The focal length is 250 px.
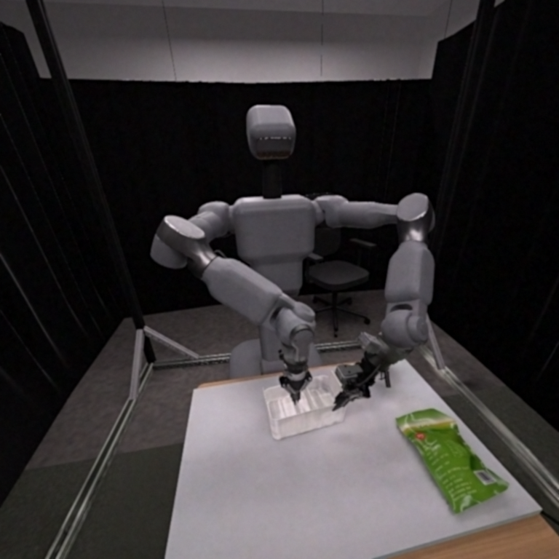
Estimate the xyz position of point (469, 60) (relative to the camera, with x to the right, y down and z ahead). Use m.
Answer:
(0.978, -1.124, 1.281)

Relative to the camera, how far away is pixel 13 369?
1341 mm

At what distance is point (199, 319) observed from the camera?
2471 millimetres

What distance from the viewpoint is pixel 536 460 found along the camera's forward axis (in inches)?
46.15

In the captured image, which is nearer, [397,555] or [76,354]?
[397,555]

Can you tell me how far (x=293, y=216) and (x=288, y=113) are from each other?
323 mm

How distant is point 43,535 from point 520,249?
277.5cm

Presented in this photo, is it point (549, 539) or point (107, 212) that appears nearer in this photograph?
point (549, 539)

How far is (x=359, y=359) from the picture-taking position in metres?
1.871

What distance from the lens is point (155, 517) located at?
1063mm

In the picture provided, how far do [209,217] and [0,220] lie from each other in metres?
1.483

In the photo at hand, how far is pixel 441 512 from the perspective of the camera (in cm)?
53.8

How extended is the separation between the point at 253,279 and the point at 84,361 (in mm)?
1977

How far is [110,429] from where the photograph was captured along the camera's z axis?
1.441 m

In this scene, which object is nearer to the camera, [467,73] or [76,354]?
[467,73]

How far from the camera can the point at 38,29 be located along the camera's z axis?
1.079 meters

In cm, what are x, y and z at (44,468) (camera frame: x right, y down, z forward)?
(-119.1, 95.6, 126.1)
